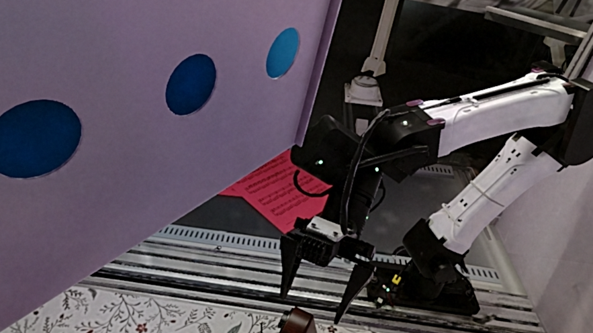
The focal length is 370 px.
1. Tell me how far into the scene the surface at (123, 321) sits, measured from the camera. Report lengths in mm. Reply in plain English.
It's about 599 millimetres away.
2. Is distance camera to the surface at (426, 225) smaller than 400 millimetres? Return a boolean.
False
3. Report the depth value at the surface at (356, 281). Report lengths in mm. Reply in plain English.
Depth: 430 millimetres.
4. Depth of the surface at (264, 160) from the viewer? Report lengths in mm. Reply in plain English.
I'd say 172 millimetres.
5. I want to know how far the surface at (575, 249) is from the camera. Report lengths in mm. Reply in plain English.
It's roughly 627 millimetres from the lens.
